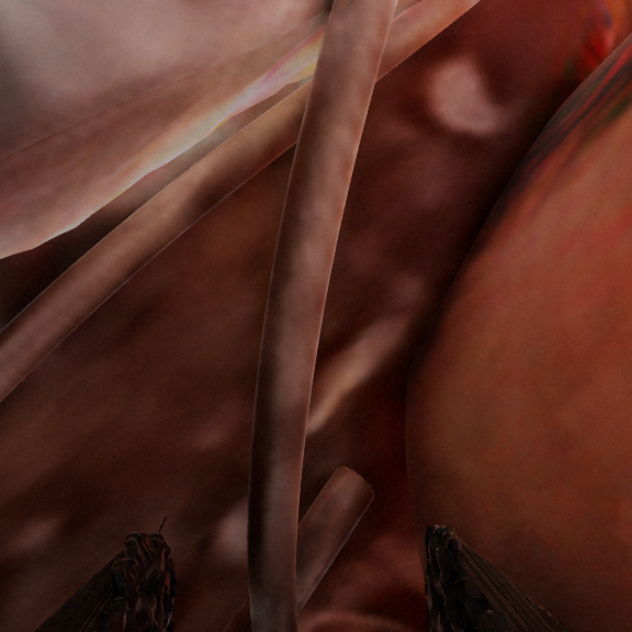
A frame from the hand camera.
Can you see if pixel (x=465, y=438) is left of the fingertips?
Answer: No
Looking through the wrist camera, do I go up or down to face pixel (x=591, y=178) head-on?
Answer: Up
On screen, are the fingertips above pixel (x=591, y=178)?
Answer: No
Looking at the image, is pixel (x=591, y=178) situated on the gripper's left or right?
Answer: Right
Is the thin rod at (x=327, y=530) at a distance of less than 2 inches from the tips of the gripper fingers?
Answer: Yes
